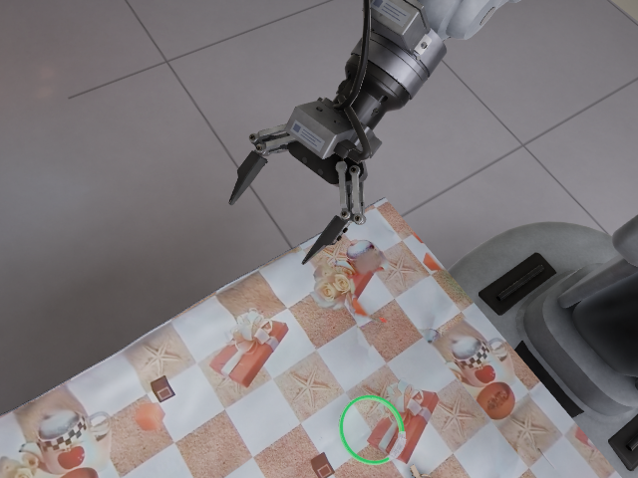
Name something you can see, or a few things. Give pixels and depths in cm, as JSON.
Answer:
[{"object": "green bangle", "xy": [401, 444], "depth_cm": 62.6}]

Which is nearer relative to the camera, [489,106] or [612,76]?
[489,106]

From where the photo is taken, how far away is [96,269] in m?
1.226

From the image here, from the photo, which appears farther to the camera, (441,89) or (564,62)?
(564,62)

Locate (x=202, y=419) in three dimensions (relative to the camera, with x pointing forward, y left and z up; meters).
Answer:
(0.618, 0.139, -0.216)

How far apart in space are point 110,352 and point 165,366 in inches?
23.03

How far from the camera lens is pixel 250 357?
65.9 centimetres

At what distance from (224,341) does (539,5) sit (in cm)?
186.1

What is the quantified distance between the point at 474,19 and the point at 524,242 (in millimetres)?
754

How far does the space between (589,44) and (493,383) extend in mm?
1637

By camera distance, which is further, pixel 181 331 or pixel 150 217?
pixel 150 217

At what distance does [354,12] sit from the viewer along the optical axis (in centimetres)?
178.8

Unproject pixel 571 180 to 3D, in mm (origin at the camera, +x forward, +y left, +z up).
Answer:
(1566, -740, 171)

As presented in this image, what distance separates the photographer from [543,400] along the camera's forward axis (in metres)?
0.691

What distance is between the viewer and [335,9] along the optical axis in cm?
178.2

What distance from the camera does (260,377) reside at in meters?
0.650

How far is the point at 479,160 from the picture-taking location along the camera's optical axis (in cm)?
155.3

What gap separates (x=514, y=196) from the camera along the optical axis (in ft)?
4.950
